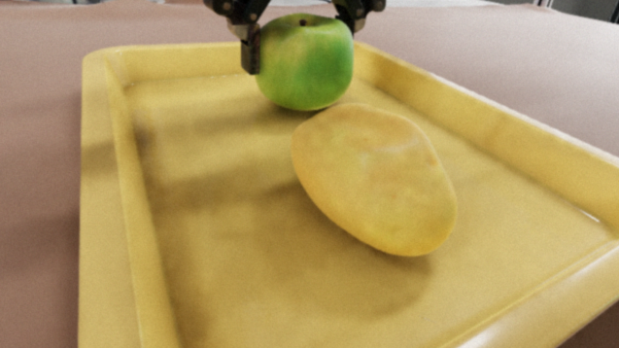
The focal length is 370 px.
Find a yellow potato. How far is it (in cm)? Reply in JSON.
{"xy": [415, 213], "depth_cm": 14.0}
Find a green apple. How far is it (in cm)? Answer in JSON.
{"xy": [290, 64], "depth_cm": 26.0}
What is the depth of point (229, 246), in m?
0.163
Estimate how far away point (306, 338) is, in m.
0.129
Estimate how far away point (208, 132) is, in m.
0.253
